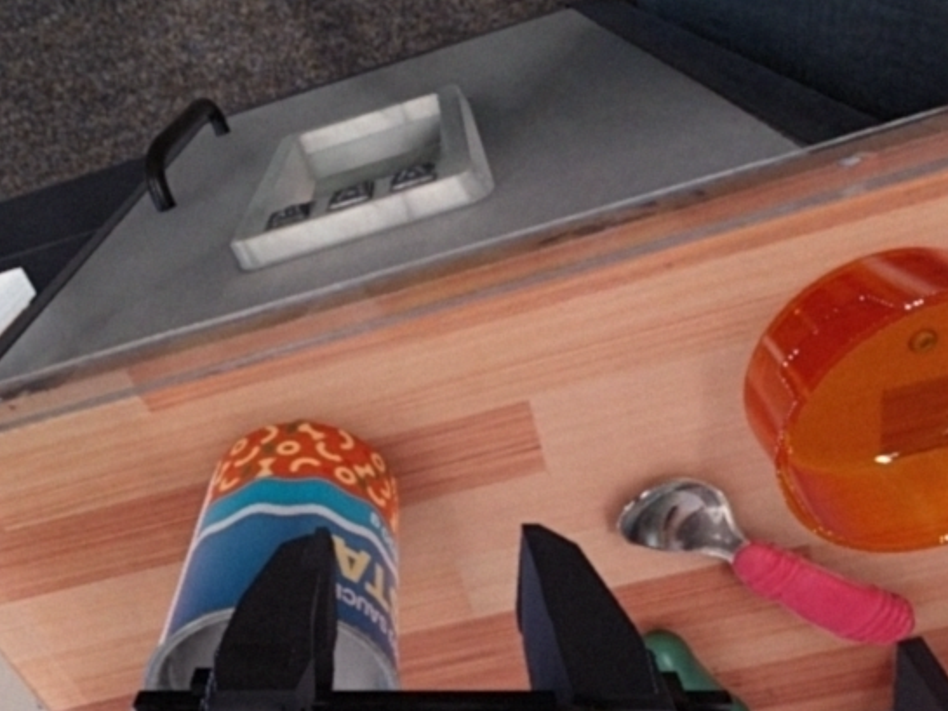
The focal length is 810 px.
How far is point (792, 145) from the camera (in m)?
0.282
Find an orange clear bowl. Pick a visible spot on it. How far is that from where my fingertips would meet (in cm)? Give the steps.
Where the fingertips would meet: at (433, 576), depth ≈ 17.0 cm
Orange clear bowl: at (893, 400), depth ≈ 25.4 cm
Forward = object depth − fingertip depth = 25.4 − 17.0 = 8.4 cm
Right of the fingertips ≈ 14.6 cm
Down from the fingertips ≈ -3.7 cm
Distance = √(forward² + right² + down²) = √(8.4² + 14.6² + (-3.7)²) = 17.2 cm
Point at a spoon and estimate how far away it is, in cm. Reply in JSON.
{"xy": [806, 595], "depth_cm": 27.9}
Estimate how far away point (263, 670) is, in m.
0.125
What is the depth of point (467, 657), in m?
0.316
